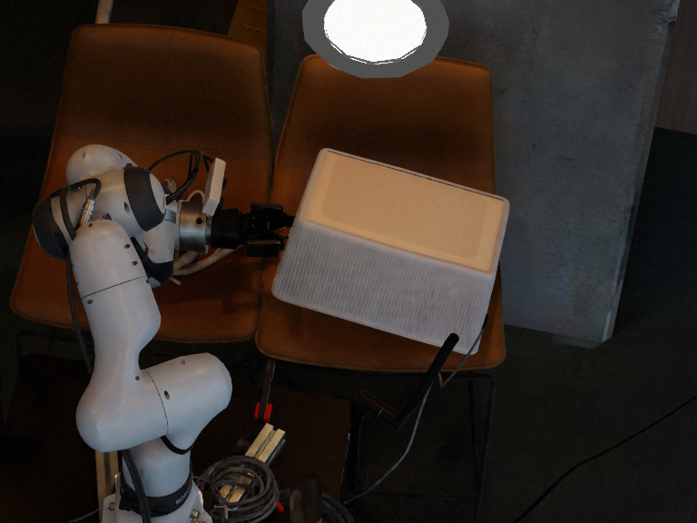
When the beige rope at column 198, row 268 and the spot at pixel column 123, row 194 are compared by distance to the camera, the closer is the spot at pixel column 123, row 194.
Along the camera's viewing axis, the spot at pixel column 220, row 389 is 4.27 m out.
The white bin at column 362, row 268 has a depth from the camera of 4.69 m.
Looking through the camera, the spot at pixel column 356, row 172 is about 4.85 m away.
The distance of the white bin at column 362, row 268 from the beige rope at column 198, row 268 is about 0.41 m.
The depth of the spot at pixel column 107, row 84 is 5.03 m.
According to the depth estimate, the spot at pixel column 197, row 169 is 4.76 m from the camera.
